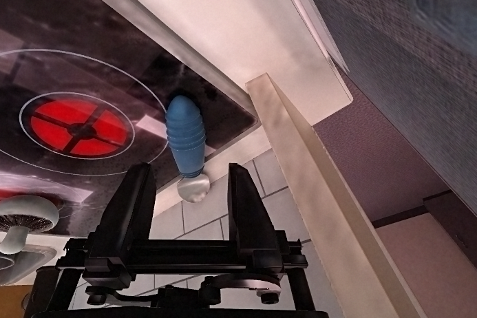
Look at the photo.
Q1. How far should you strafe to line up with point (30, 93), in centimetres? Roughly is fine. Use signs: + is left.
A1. 8

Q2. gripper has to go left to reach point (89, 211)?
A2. yes

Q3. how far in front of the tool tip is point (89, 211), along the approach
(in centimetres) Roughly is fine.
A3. 4

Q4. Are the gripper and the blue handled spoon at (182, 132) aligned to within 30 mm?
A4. yes

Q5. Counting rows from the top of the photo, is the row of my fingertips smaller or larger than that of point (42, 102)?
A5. larger

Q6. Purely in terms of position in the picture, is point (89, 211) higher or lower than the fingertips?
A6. lower

